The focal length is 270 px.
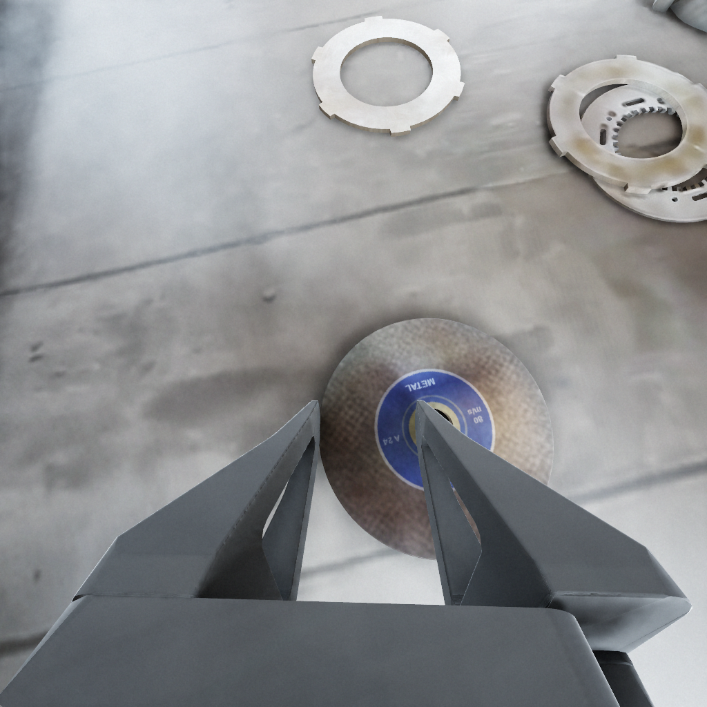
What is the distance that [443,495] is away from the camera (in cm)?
9.3

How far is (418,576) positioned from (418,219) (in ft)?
0.58

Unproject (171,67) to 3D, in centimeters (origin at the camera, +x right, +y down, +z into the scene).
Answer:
(-12.6, -19.9, 18.8)

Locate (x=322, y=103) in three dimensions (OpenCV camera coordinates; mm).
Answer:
(-20, -159, 173)

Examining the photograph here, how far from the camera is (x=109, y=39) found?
0.20 meters

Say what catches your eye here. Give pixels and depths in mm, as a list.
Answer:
- silver metal ring [335,54]: 182 mm
- friction ring [596,159]: 155 mm

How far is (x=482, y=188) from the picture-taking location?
15.9 cm

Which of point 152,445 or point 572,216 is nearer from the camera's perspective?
point 152,445

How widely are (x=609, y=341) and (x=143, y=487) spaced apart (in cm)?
23.9

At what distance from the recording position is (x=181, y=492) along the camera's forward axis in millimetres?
127

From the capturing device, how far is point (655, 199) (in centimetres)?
15.2

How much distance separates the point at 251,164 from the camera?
168 mm

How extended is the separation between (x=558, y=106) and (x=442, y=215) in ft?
0.33

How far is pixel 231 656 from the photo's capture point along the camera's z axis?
0.03 metres

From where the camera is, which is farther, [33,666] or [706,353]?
[706,353]

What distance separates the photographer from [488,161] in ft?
0.54

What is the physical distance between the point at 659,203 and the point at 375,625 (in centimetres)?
23.6

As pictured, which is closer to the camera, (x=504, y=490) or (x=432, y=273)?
(x=504, y=490)
